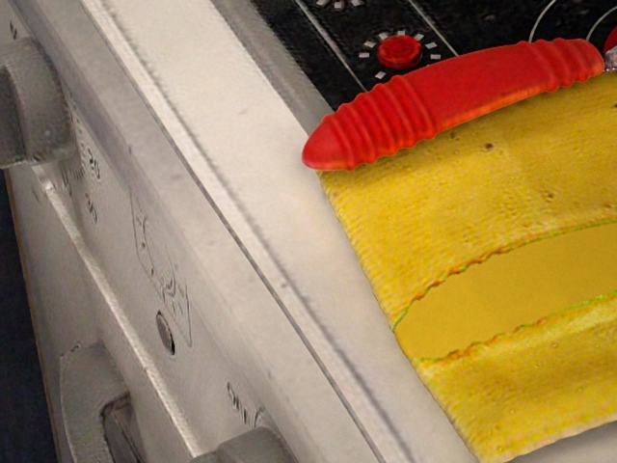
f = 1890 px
Query: What's the distance from my viewpoint to point (451, 433) (cm)? A rough figure will do.
Result: Roughly 42 centimetres
Query: Order point (44, 424) and point (378, 365) by distance to the camera: which is closest?
Result: Point (378, 365)
Query: the depth at the red handled utensil at pixel (483, 72) (cm)? A rough figure will do.
Result: Roughly 48 centimetres
Query: farther from camera: point (92, 394) than point (403, 154)?
Result: Yes
